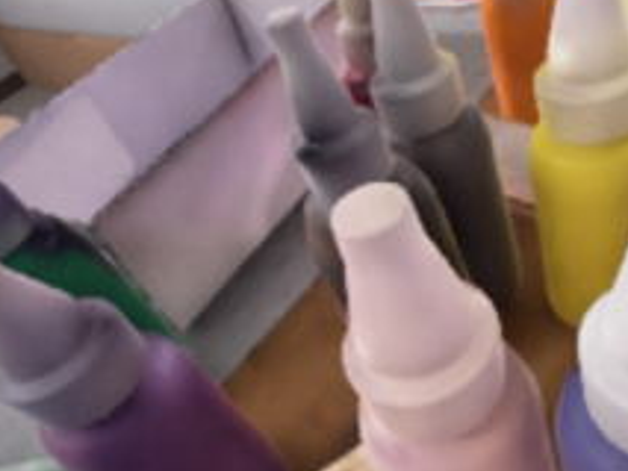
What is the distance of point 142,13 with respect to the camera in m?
1.866

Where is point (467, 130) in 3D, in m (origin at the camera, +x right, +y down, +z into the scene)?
(0.039, -0.025, 0.140)

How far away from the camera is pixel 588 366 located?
0.220 feet

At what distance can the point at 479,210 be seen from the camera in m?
0.150

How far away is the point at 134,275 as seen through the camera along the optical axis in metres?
0.197

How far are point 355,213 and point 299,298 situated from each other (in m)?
0.145

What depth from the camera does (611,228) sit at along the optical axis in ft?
0.423

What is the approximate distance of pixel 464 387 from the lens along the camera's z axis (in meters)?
0.077

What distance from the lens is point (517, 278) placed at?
0.172 m

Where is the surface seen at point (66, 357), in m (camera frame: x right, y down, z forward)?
(-0.043, 0.022, 0.112)

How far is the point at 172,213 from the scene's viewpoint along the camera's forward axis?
20.4 centimetres

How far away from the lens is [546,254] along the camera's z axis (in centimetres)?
15.0

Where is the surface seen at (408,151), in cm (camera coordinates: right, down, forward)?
(2.5, -2.0, 14.2)
